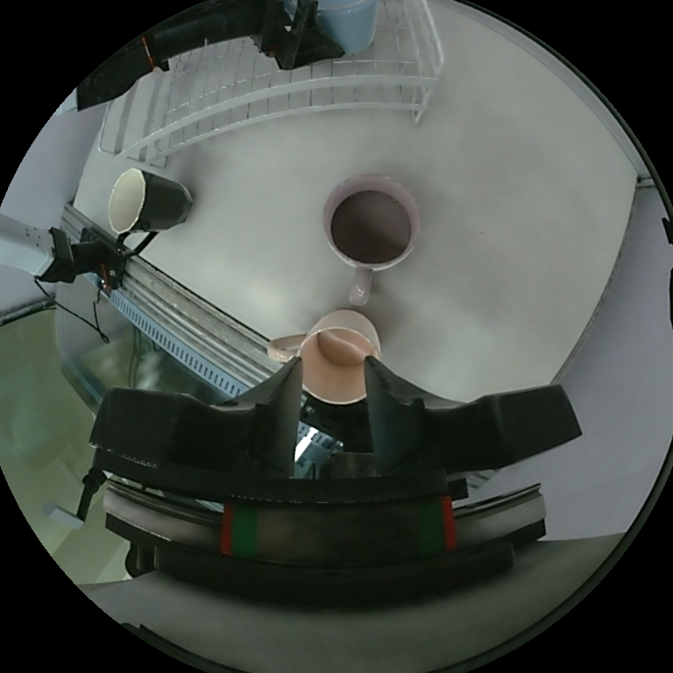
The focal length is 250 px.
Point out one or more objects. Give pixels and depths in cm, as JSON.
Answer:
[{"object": "purple cup", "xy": [381, 232], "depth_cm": 27.6}, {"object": "black cup", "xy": [167, 204], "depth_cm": 23.2}, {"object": "white dish rack", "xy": [236, 100], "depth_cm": 15.2}]

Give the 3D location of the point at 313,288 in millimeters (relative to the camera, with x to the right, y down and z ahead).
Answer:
(-30, -62, 317)

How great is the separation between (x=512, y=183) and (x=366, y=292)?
27.0 centimetres

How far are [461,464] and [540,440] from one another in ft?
0.058

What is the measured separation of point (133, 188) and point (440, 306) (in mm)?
454

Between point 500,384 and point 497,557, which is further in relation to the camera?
point 500,384

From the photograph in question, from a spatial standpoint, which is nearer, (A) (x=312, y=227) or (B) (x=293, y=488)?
(B) (x=293, y=488)

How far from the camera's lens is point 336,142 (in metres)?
0.251

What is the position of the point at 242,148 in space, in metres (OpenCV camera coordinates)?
(-0.133, -0.265, 0.262)

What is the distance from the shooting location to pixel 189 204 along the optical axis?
0.918ft

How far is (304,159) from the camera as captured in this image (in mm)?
263

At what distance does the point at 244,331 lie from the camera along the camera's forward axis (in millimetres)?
346

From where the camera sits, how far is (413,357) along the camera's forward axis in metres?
0.330

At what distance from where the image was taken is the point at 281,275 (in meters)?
0.316

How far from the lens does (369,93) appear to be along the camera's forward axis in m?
0.219

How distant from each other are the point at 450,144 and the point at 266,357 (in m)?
0.397

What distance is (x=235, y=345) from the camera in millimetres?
355

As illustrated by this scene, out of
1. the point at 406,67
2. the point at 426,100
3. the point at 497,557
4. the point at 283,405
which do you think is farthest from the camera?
the point at 406,67
